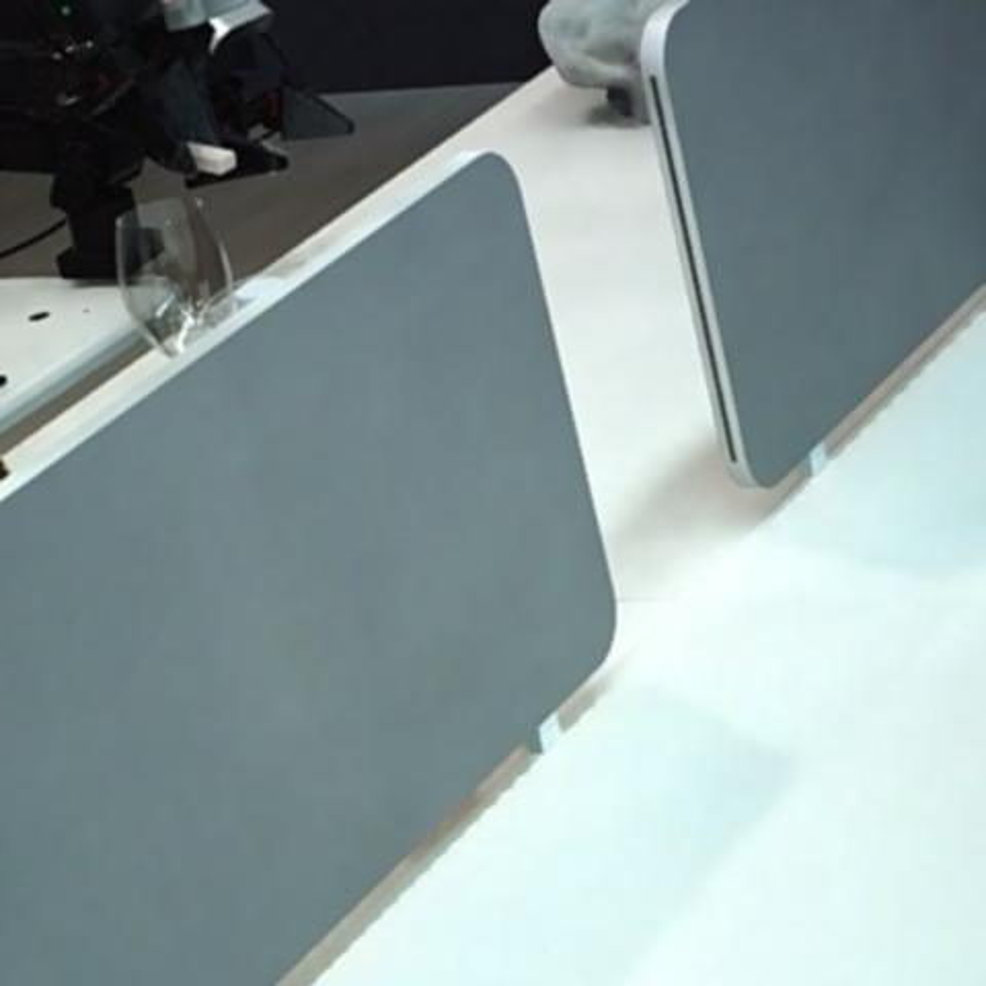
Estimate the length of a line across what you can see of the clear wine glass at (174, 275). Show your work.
Actual size ≈ 7.9 cm
Endpoints: (121, 293), (227, 258)
Size in the image = √((227 − 121)² + (293 − 258)²) = 112 px
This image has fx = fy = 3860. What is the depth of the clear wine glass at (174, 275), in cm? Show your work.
Distance from the camera = focal length × actual size / size in the image = 3860 × 7.9 / 112 = 272.3 cm
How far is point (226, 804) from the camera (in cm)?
196.0
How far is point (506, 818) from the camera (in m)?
2.16
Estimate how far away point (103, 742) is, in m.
1.87
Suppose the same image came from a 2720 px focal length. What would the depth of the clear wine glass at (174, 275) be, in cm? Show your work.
Distance from the camera = focal length × actual size / size in the image = 2720 × 7.9 / 112 = 191.9 cm
